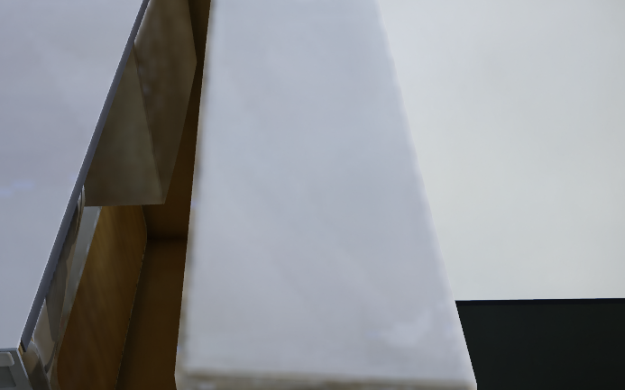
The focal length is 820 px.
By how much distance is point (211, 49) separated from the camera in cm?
17.4

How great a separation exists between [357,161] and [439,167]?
1116 mm

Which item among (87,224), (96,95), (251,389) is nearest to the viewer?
(251,389)

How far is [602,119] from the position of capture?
52.17 inches

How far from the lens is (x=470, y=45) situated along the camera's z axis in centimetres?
153.4

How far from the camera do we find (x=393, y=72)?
0.180m

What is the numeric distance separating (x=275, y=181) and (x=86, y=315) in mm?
329

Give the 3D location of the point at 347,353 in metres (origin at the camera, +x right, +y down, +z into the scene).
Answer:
(0.005, 0.022, 0.114)

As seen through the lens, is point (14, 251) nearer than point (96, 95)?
Yes

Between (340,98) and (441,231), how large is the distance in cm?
99.1

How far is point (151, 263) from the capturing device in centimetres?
58.9

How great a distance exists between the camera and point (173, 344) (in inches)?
20.81

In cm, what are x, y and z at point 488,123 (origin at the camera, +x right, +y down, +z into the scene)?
(28.3, -11.5, 133.4)

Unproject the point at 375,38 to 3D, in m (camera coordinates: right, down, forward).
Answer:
(0.015, -0.037, 0.191)

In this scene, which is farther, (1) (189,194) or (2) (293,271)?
(1) (189,194)

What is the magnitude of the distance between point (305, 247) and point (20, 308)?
0.148 feet

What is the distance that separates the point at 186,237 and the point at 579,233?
0.685 meters

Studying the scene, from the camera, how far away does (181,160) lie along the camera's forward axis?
56.4 centimetres

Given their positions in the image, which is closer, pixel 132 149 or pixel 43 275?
pixel 43 275

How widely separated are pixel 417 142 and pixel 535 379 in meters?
0.698

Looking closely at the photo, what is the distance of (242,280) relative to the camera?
0.122m

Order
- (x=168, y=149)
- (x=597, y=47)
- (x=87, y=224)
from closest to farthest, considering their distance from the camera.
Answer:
(x=168, y=149) < (x=87, y=224) < (x=597, y=47)

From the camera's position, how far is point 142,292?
0.567 m
